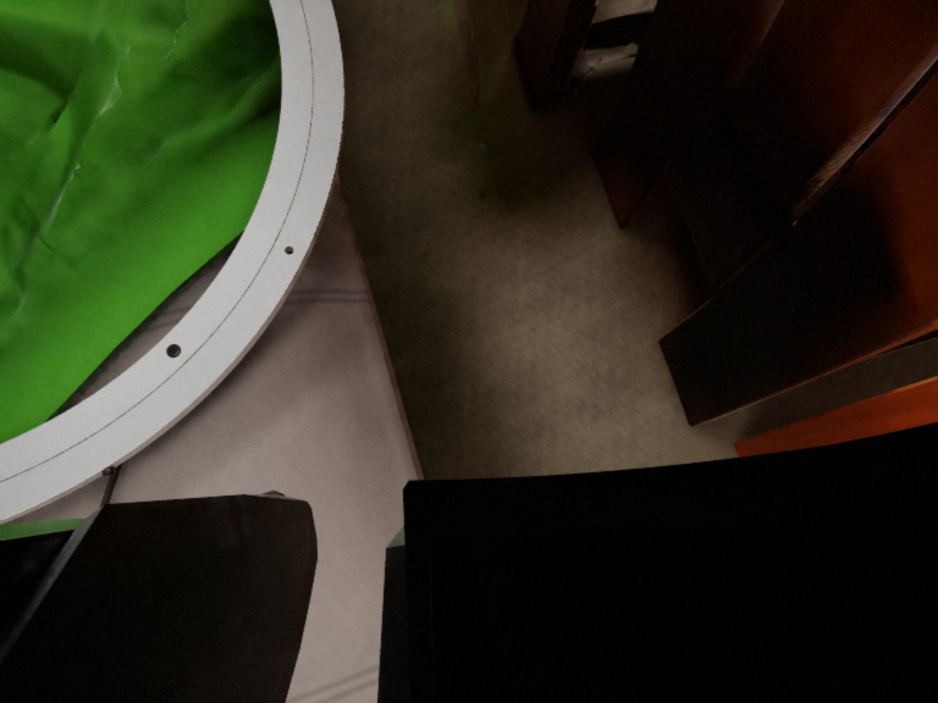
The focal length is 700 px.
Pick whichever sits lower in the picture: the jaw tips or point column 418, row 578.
Point column 418, row 578.
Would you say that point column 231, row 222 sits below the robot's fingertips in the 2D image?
No.
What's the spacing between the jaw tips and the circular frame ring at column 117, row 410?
About 22.1 cm.
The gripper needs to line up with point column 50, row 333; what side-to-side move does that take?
17.5 cm left.
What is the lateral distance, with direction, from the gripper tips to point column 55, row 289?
17.6 cm left.
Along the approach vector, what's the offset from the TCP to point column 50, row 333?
About 20.2 cm.
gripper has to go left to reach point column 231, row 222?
Yes.
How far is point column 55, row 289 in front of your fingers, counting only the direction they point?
About 21.7 cm.
